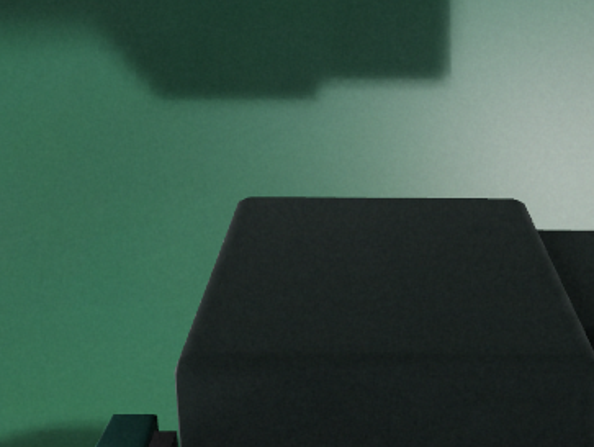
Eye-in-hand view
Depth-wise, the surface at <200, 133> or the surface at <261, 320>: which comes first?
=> the surface at <261, 320>
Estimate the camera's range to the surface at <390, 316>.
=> 7.7 centimeters
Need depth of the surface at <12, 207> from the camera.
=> 20.7 centimeters
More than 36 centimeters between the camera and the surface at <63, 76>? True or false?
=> false
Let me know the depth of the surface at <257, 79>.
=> 19.1 centimeters
